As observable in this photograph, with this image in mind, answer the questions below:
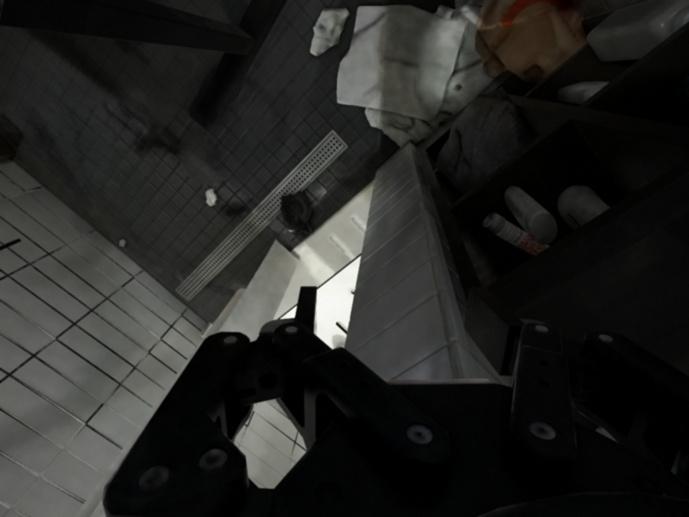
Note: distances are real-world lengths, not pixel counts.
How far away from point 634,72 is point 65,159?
5.260 feet

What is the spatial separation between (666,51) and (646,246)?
0.346m

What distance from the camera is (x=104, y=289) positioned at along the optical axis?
1299 millimetres

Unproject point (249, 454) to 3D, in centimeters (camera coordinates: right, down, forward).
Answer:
(-34.4, 71.4, 132.8)

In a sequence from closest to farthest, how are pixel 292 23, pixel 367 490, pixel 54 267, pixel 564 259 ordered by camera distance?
pixel 367 490 → pixel 564 259 → pixel 292 23 → pixel 54 267

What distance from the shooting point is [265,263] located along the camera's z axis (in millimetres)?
1153

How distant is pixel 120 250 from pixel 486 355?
1.603 m

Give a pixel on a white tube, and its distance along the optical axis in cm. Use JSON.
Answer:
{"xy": [531, 215], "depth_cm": 43.3}

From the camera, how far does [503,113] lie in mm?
655

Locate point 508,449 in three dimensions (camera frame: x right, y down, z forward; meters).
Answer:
(0.035, 0.040, 0.077)

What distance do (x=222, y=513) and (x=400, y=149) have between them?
1.126m

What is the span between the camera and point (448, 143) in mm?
719

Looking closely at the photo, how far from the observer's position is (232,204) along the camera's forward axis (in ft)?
4.256

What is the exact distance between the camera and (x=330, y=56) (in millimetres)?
1059

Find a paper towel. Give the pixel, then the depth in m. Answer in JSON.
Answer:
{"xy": [382, 69], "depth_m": 1.002}

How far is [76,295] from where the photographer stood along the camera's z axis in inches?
47.66

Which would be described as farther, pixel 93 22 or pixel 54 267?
pixel 54 267

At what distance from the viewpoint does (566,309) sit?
0.293 metres

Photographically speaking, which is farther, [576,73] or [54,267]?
[54,267]
